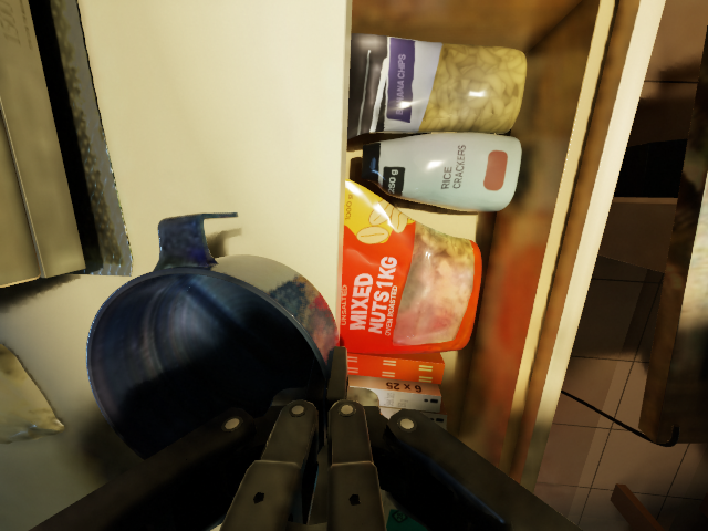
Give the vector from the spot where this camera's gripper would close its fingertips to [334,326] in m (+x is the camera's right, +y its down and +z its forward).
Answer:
(0.000, -0.017, 0.008)

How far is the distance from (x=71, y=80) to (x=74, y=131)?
0.118 feet

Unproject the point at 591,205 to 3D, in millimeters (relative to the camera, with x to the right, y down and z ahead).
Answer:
(215, -55, 252)

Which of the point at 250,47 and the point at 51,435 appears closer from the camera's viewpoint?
the point at 250,47

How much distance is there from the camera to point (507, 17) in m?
0.287

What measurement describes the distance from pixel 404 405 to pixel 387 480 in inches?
13.50

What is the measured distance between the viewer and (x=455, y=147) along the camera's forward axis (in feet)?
1.022

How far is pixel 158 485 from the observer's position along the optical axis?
0.067 m

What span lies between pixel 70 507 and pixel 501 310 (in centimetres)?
40.8

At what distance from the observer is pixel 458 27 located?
0.308 metres

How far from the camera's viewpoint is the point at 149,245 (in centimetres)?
24.1

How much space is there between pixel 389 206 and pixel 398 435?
0.945 feet

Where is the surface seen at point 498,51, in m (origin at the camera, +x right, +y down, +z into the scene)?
(0.157, -0.232, 0.303)

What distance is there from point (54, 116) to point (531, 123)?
46.2cm

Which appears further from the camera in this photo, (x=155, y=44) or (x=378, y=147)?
(x=378, y=147)

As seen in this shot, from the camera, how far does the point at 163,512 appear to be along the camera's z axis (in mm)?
68

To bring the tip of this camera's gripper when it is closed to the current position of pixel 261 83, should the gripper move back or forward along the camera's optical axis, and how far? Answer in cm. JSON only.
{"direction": "forward", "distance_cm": 6.8}

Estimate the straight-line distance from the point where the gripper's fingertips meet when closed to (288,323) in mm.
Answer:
37

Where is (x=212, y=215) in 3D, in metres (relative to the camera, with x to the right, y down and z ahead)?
(-0.060, -0.021, 0.118)

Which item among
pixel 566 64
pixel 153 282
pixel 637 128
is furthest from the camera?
pixel 637 128

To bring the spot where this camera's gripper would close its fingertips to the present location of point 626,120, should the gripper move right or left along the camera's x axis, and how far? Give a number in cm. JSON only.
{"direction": "right", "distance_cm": 23.9}

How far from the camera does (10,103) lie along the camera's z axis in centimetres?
16.7

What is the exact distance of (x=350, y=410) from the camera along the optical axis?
8.8 cm

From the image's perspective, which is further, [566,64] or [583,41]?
[566,64]

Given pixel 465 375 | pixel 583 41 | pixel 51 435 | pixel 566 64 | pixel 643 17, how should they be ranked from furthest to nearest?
pixel 465 375 > pixel 51 435 > pixel 566 64 > pixel 583 41 > pixel 643 17

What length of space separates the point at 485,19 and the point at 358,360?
0.432 m

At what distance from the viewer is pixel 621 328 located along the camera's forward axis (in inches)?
46.11
